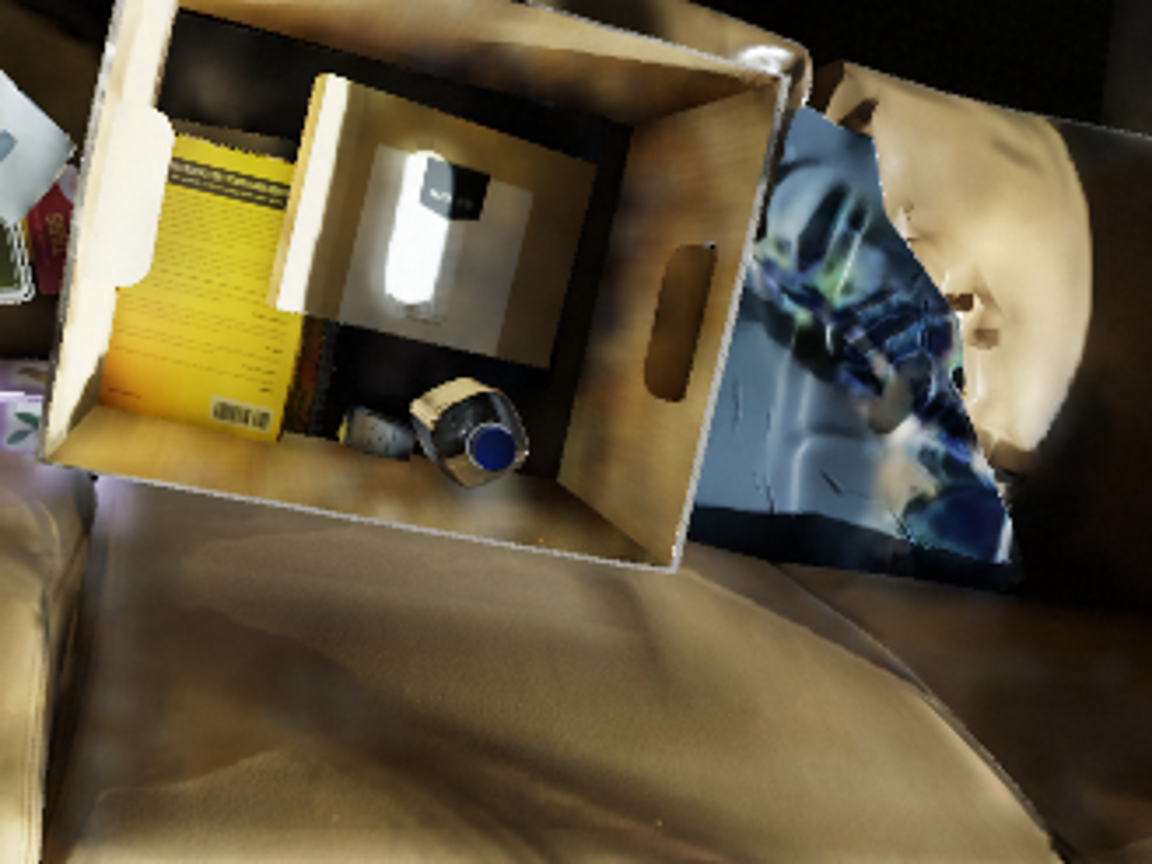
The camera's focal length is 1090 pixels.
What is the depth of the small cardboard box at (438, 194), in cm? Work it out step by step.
True size ~ 15.8 cm
Edges: (404, 335), (457, 119)
Size in the image = sqrt((457 - 404)**2 + (335 - 119)**2) = 222 px
Depth = focal length * true size / size in the image = 1090 * 15.8 / 222 = 77.6 cm
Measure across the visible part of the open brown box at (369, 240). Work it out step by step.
True size ~ 40.2 cm
Edges: (77, 179), (734, 317)
Size in the image = sqrt((734 - 77)**2 + (317 - 179)**2) = 671 px
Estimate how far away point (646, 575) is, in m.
0.780
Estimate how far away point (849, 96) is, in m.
1.033
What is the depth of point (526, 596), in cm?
70.0
